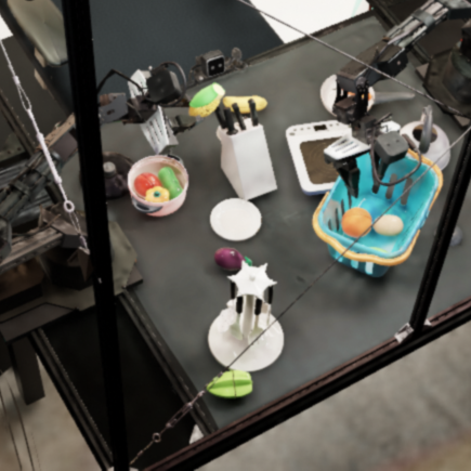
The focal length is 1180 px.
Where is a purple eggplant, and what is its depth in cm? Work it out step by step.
Pixel: (234, 259)
Opposite edges: (214, 259), (250, 259)
Span in pixels = 250 - 214 = 36 px
Real span: about 6.8 cm
Distance from the camera = focal length * real span / span in pixels = 1180 * 6.8 / 36 = 222.9 cm
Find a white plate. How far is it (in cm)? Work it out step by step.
Pixel: (246, 220)
Opposite edges: (210, 219), (261, 219)
Span in pixels = 261 - 210 = 51 px
Real span: about 10.1 cm
Distance from the camera = focal length * real span / span in pixels = 1180 * 10.1 / 51 = 233.7 cm
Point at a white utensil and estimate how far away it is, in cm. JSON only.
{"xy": [224, 322], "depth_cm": 211.8}
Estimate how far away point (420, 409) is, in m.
2.961
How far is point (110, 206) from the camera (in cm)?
230.3
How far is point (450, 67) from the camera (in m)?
2.487
